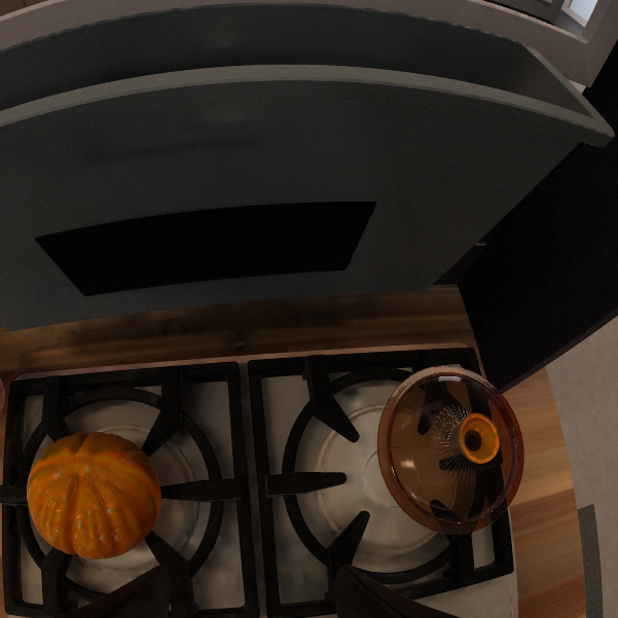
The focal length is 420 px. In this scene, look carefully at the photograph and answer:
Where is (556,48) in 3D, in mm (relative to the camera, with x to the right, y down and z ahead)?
(101, -108, 126)

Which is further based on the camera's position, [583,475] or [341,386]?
[583,475]

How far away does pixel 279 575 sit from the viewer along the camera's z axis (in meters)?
0.172

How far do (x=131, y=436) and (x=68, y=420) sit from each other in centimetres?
4.2

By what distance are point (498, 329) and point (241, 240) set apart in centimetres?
17.3

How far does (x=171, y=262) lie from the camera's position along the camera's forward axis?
0.152 m

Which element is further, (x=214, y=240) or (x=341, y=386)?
(x=341, y=386)

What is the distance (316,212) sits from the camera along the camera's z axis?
0.450 ft

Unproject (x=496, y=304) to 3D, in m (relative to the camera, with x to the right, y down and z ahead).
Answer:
(0.116, -0.006, 0.242)

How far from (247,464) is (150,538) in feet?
0.198

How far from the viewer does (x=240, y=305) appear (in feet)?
0.841

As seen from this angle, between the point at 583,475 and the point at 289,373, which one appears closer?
the point at 289,373

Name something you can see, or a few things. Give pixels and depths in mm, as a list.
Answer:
- amber glass lid [468,470]: 176 mm
- orange pumpkin [98,520]: 126 mm

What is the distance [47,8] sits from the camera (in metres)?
0.088

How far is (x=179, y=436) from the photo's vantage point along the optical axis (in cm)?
20.0

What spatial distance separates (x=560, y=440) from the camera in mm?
241

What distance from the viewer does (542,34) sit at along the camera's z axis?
121 millimetres
